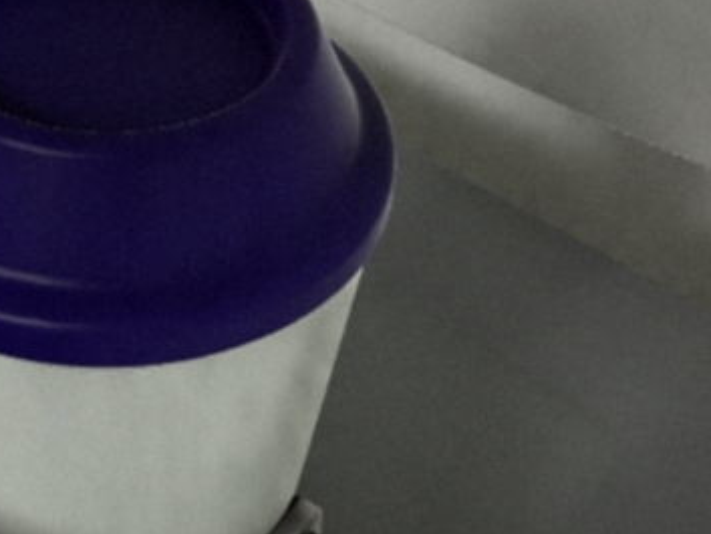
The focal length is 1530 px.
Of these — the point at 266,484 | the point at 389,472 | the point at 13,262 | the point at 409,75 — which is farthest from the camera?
the point at 409,75

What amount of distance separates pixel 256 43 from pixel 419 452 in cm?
19.0

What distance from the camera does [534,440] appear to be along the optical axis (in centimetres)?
41.4

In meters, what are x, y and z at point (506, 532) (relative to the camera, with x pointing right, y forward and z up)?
(0.038, 0.390, -0.067)

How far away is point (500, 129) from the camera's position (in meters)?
0.671

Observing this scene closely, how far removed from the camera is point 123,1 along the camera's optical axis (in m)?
0.245

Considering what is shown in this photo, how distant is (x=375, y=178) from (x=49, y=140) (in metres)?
0.055

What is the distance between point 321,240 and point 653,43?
0.232 m

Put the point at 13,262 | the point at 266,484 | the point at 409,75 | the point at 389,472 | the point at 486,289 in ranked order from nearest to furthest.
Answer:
the point at 13,262 → the point at 266,484 → the point at 389,472 → the point at 486,289 → the point at 409,75

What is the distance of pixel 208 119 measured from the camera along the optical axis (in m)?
0.214

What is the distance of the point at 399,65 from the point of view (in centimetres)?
69.0

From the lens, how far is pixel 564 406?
1.392ft

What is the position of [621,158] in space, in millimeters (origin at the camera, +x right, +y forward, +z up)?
(109, 636, 45)

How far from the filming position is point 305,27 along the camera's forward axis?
0.234 metres

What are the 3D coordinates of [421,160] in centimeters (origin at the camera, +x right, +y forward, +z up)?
(2.2, 49.9, 3.5)

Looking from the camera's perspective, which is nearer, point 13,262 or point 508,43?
point 13,262

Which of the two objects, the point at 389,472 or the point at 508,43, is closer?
the point at 389,472

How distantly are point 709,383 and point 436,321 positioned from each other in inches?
3.09

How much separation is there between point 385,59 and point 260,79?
0.466 meters

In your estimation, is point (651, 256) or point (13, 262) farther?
point (651, 256)

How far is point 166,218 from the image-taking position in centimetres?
21.3

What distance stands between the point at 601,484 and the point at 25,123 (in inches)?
9.36

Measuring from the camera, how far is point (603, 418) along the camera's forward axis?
424 mm
